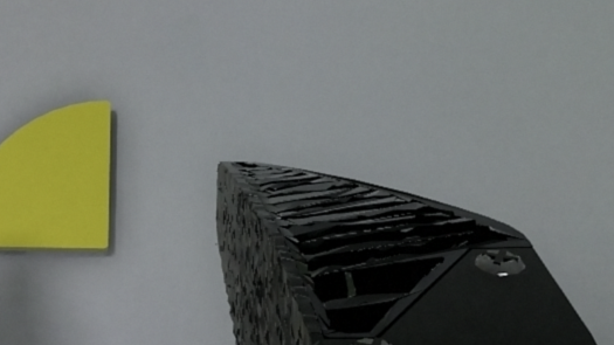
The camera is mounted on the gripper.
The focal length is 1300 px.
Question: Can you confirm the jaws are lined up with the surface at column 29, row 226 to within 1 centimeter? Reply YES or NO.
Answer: NO

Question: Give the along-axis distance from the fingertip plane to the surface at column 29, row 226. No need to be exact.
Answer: approximately 4 centimeters

